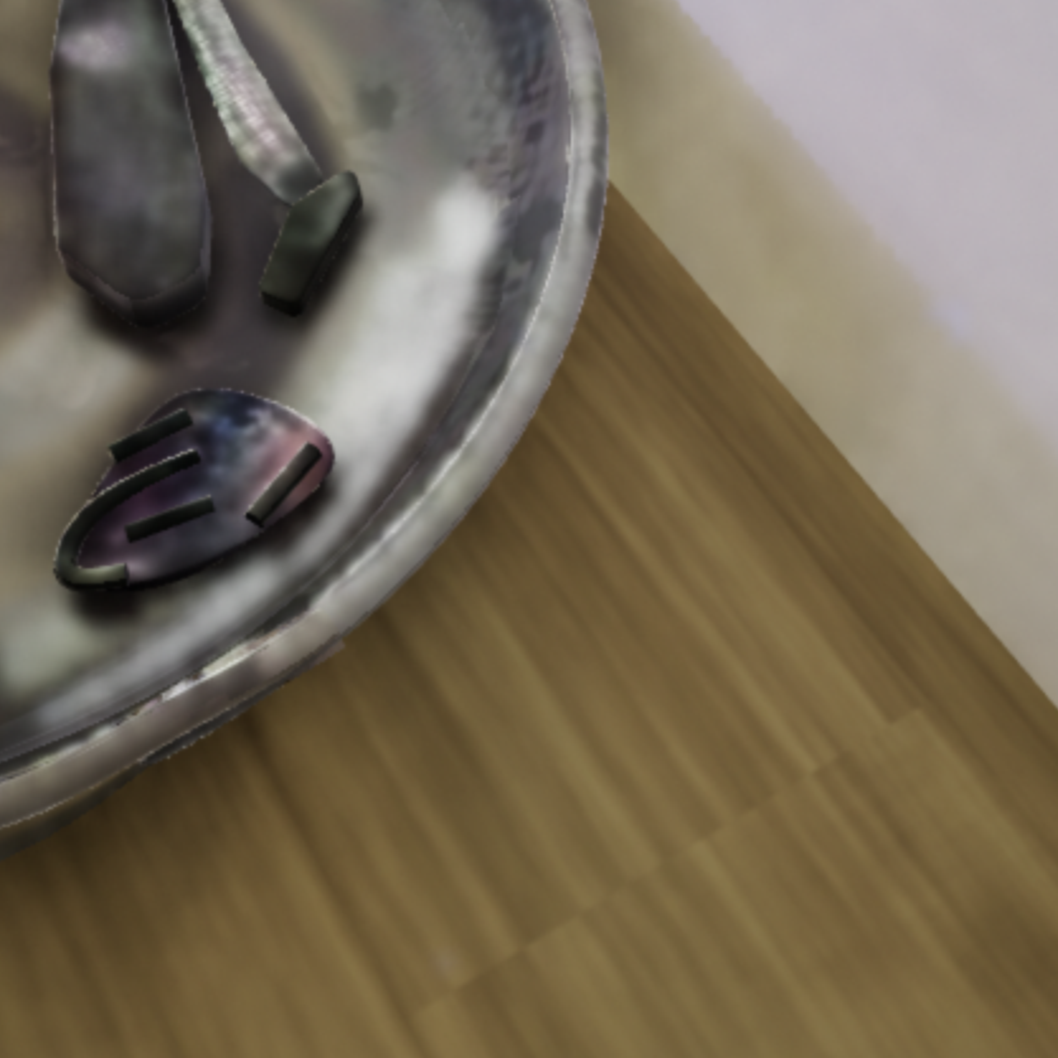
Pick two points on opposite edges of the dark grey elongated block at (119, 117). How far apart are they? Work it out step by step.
Actual size ~ 2.7 cm
Endpoints: (51, 120), (190, 114)
Apparent size = sqrt((190 - 51)**2 + (120 - 114)**2) = 139 px
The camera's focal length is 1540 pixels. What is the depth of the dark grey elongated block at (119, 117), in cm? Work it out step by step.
Depth = focal length * actual size / apparent size = 1540 * 2.7 / 139 = 29.9 cm
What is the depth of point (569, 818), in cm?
25.0
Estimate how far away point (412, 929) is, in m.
0.238
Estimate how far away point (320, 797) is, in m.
0.249
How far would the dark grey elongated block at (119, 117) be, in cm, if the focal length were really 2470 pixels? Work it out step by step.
Depth = focal length * actual size / apparent size = 2470 * 2.7 / 139 = 48.0 cm
